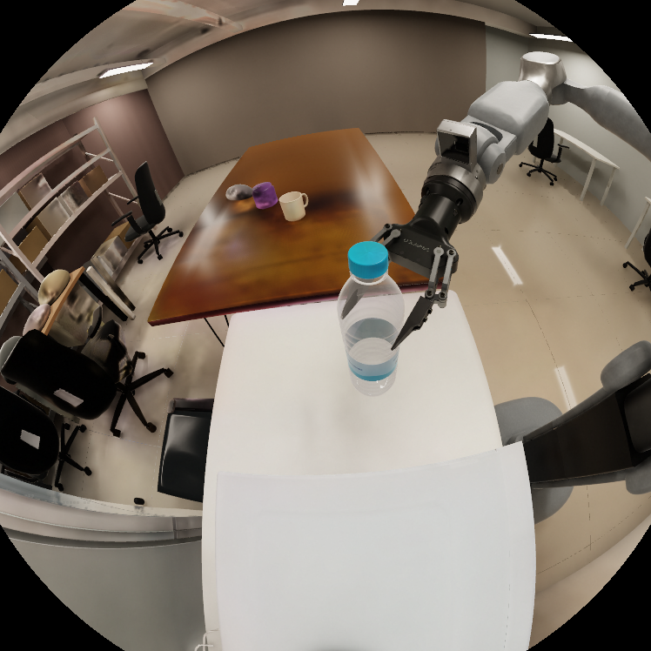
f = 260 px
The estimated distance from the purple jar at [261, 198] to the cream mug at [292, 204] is 230 mm.
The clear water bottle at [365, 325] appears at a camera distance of 223 mm.
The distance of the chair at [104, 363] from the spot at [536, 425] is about 2140 mm.
